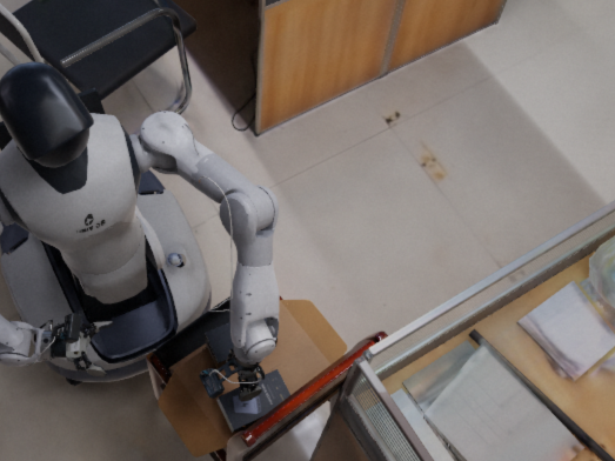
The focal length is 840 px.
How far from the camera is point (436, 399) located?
2.121m

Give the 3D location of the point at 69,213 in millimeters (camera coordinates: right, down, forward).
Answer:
(-537, -38, 1893)

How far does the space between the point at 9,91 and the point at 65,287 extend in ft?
3.655

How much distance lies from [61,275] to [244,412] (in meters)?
0.800

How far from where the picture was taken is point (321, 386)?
2.010 meters

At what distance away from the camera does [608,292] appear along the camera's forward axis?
2.241 metres

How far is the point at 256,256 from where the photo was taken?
74.96 inches

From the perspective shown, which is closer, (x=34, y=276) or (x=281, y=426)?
(x=281, y=426)

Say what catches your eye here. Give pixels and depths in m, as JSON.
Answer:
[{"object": "black rod", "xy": [592, 447], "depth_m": 2.106}, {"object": "gray folder", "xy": [425, 388], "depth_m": 2.152}]

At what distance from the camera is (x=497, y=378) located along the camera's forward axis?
2161mm

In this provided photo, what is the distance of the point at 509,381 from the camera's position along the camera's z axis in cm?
215.9

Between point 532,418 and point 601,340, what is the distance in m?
0.307

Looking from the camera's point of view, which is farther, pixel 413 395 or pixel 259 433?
pixel 413 395

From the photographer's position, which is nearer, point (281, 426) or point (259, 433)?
point (259, 433)

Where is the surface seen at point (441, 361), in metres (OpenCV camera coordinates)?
(0.345, 0.338, 2.189)

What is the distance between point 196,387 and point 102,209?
2.121 ft

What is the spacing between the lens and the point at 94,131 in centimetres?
189.5

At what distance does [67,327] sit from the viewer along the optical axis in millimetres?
2036
